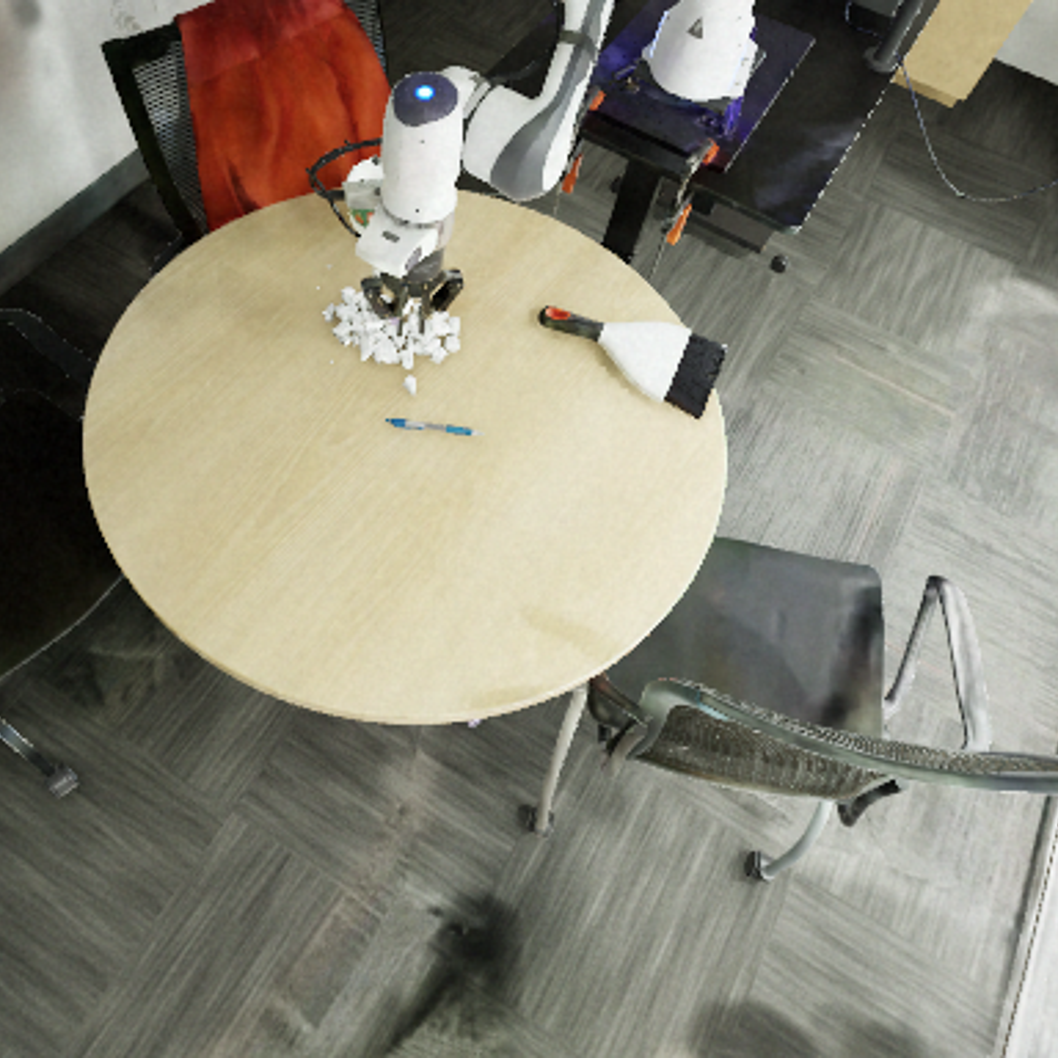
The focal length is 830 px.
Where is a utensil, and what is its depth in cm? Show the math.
Position in the image: (670, 370)
Endpoints: (540, 309), (713, 383)
Apparent size = √((713 - 540)² + (383 - 309)²) = 188 px
Physical size ≈ 28.5 cm
Depth = focal length · physical size / apparent size = 830 · 28.5 / 188 = 125.8 cm
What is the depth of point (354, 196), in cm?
101.7
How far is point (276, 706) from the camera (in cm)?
171.2
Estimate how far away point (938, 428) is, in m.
2.190
